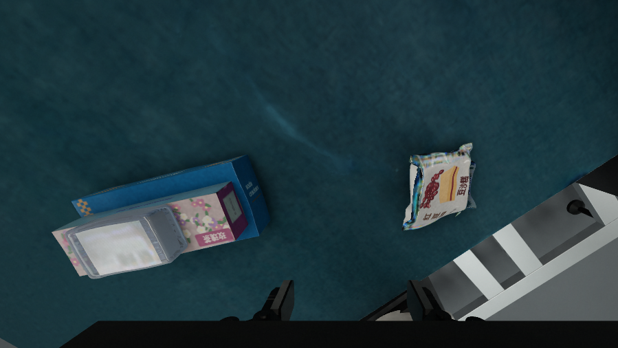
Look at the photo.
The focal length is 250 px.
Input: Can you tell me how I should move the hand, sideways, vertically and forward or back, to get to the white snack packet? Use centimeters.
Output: 10.2 to the right, 6.7 up, 11.8 forward
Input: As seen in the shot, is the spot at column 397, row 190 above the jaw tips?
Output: yes
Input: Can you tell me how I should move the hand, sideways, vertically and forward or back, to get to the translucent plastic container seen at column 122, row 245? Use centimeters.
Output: 21.7 to the left, 1.6 up, 4.7 forward
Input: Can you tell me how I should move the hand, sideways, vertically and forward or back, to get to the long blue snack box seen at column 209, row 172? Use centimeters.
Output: 16.3 to the left, 7.9 up, 10.9 forward
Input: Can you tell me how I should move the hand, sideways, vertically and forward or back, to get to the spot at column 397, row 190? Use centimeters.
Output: 6.9 to the right, 5.0 up, 16.5 forward
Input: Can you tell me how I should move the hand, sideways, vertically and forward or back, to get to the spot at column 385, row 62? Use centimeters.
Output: 4.4 to the right, 21.0 up, 13.8 forward
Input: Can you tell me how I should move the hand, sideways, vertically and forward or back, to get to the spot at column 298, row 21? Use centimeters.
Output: 5.8 to the left, 25.1 up, 13.0 forward
